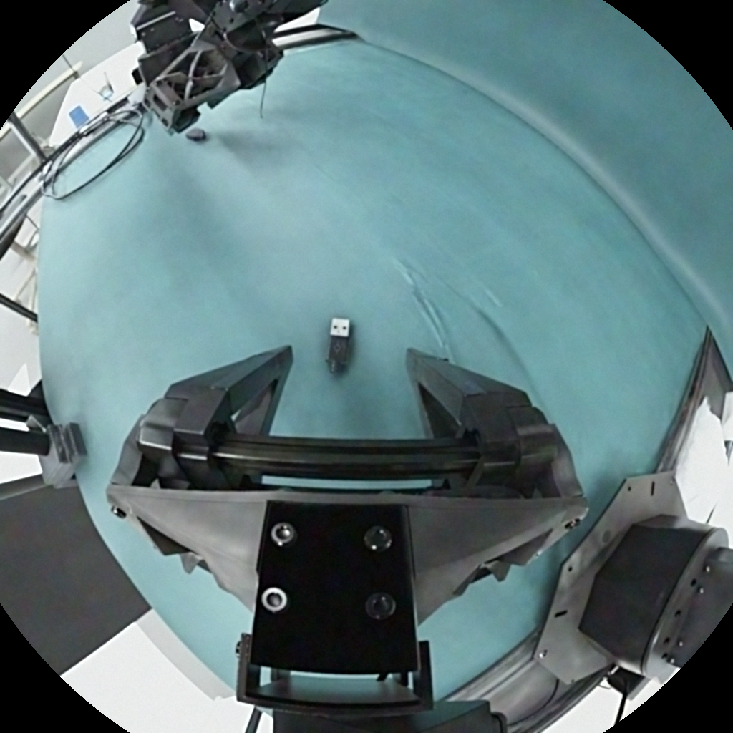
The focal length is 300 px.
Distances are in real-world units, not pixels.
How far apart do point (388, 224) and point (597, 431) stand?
25.2 centimetres

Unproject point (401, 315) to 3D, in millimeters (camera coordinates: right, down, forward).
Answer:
(25, -37, 212)

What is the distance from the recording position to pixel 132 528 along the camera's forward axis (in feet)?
0.521

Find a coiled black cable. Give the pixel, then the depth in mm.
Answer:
(116, 159), 240 mm

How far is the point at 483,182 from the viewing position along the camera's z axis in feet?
0.842

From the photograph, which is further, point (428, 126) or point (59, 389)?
point (428, 126)

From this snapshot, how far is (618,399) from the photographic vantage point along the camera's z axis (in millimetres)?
209

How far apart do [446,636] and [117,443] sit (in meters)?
0.293

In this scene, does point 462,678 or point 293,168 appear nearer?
point 462,678

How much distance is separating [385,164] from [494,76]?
1.098ft

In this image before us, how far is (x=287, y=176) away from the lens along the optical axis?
0.242 m

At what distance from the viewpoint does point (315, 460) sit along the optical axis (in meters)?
0.083

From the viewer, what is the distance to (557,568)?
17.1cm

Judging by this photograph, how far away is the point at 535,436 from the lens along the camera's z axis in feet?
0.262

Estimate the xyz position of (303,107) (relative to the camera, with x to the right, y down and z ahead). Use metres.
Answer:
(-0.080, -0.333, 0.279)

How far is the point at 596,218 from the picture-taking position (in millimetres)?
265

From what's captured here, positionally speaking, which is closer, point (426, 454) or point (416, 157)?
point (426, 454)
